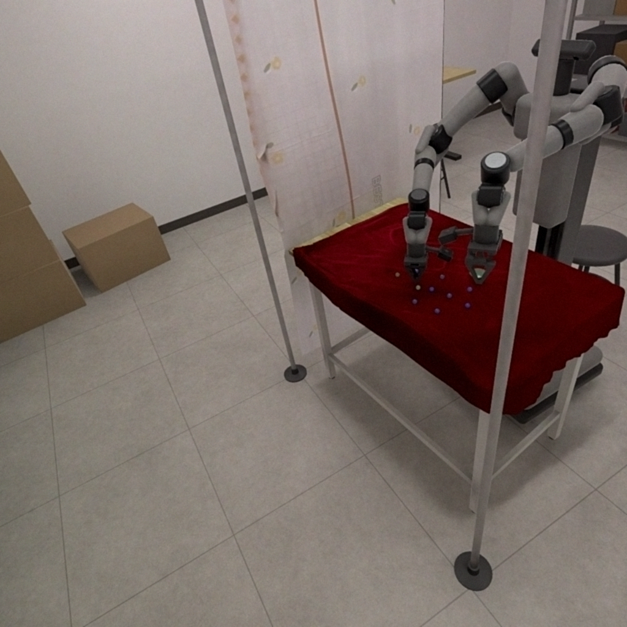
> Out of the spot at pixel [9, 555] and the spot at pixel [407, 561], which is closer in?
The spot at pixel [407, 561].
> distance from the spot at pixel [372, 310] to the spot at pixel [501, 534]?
~0.91 metres.
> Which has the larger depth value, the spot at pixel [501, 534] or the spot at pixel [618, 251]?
The spot at pixel [618, 251].
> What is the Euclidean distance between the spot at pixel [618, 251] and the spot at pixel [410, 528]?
~1.45 metres.
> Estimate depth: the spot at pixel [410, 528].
~1.63 metres.
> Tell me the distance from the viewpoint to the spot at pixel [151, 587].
~1.61 metres.
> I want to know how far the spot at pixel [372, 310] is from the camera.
~1.45 metres.
